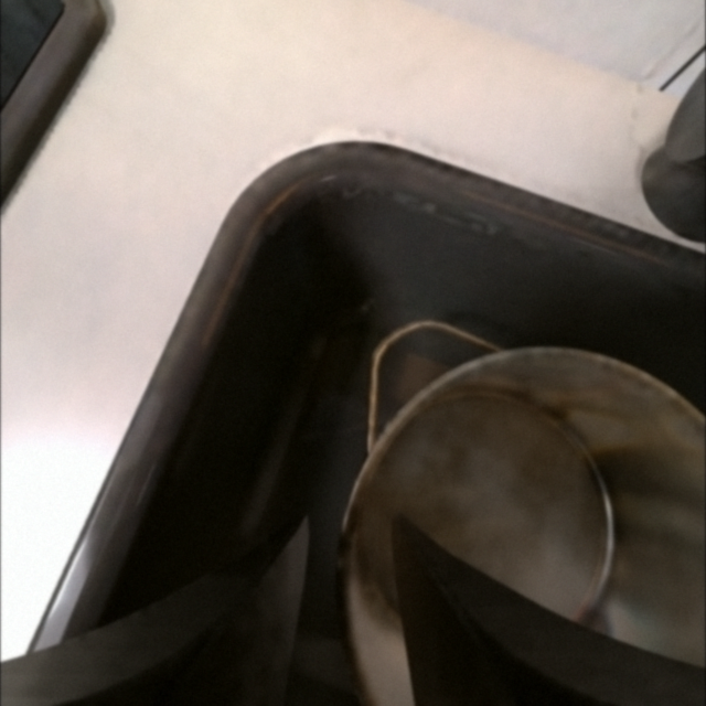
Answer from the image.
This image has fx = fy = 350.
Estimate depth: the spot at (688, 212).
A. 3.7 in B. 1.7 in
A
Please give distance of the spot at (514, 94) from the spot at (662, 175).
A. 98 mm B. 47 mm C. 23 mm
B
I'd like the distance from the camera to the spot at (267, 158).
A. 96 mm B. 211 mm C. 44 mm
A
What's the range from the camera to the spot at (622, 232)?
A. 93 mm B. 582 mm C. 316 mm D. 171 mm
A
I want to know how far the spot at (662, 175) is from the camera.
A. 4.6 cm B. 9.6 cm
B
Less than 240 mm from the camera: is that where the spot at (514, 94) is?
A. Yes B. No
A
